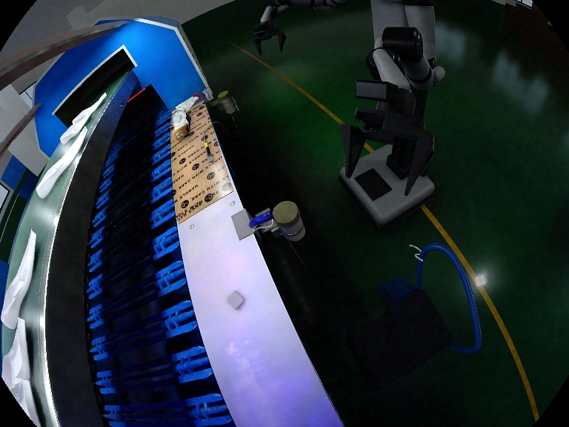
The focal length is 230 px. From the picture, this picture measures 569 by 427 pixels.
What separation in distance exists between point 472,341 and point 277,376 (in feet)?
4.057

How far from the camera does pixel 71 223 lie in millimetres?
308

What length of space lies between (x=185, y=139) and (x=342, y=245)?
3.511ft

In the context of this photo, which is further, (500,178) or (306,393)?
(500,178)

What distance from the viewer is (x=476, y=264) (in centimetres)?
103.1

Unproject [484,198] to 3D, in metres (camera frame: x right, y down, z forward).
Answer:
(1.483, -0.112, 1.200)

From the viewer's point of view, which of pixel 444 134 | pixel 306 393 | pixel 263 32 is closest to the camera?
pixel 306 393

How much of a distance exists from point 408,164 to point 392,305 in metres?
0.816

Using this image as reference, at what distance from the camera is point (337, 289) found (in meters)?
1.235

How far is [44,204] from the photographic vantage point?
0.364 metres

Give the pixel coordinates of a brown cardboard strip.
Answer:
(190, 161)

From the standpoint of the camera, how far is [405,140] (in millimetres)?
1010

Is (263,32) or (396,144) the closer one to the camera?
(263,32)

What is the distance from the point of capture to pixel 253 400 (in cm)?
38.3

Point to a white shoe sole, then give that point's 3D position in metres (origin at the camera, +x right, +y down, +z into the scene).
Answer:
(32,249), at (-0.495, 0.071, 0.238)

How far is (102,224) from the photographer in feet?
3.579

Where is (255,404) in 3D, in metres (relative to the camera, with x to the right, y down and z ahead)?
(-0.064, 0.430, 0.377)

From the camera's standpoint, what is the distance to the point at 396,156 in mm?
1165

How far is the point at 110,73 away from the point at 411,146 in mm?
2025
